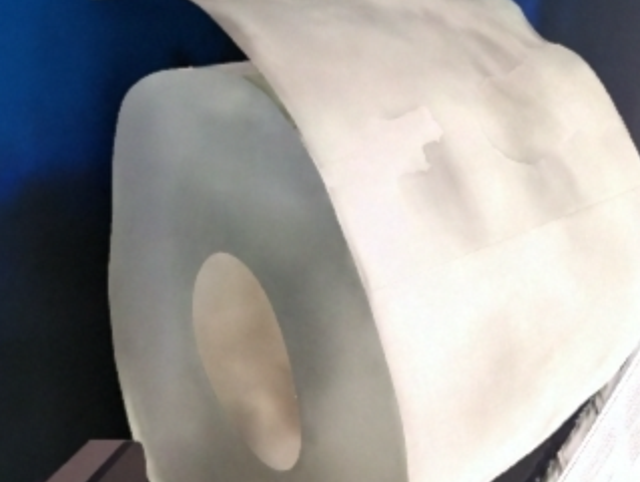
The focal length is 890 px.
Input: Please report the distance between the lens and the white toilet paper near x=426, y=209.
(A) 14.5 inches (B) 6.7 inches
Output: B
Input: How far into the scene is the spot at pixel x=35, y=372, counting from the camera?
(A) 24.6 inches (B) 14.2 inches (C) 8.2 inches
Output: C
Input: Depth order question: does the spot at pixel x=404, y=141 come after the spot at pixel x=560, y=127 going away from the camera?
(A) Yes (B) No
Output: B
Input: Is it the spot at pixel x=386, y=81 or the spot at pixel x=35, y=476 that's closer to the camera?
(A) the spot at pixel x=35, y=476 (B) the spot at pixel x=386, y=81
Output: B
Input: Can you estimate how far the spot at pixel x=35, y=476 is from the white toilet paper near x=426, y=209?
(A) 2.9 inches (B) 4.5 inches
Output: B
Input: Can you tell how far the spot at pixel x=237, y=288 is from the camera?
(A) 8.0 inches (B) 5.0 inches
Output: A
